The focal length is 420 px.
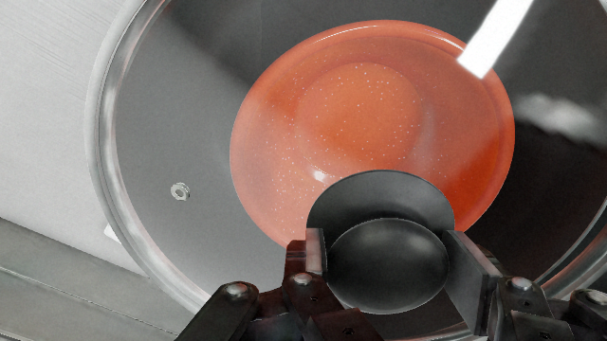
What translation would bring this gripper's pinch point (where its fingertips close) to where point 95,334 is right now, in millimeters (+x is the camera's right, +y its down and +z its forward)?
(-192, 97, 158)

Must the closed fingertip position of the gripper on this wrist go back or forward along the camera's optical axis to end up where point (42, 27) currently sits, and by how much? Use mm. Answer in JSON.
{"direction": "forward", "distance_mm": 98}

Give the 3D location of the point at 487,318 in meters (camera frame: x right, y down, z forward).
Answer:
(0.058, 0.047, 0.132)

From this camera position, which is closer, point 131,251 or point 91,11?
point 131,251

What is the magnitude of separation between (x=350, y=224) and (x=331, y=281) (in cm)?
2.2

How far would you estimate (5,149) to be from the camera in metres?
0.314

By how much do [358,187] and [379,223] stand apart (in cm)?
1.9

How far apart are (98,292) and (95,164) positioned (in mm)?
220

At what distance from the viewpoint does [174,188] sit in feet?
0.558

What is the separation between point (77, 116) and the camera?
0.300 metres

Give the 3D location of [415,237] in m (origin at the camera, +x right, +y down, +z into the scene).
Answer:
(0.038, 0.022, 0.141)

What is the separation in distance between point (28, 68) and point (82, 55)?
0.130 feet

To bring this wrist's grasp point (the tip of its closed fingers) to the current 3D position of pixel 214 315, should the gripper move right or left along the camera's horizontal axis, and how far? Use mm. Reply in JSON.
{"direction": "left", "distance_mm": 52}

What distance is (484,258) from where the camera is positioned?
0.457 feet

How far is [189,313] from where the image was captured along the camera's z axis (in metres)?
0.388

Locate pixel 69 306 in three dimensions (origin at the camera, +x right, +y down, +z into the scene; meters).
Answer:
(-0.184, 0.107, 0.330)

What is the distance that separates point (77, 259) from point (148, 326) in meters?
0.085

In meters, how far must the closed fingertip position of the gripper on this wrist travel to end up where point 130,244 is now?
0.121

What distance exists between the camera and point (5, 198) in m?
0.339

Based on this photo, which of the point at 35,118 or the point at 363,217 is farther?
the point at 35,118

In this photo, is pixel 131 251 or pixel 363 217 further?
pixel 131 251

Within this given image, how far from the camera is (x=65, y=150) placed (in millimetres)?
315

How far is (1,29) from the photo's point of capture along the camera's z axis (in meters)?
0.267

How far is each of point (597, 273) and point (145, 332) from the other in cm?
32.4

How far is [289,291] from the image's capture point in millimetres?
114

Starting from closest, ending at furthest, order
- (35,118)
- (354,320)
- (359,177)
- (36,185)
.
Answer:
(354,320)
(359,177)
(35,118)
(36,185)

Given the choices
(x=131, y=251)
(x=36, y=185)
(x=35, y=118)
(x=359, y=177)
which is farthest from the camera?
(x=36, y=185)
